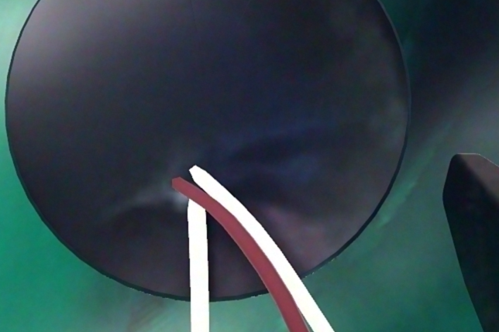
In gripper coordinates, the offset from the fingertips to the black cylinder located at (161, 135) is 0.3 inches to the left, 0.1 inches up and 0.3 inches forward.
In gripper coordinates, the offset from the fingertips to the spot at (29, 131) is 1.2 inches to the left, 0.2 inches up and 0.3 inches forward.
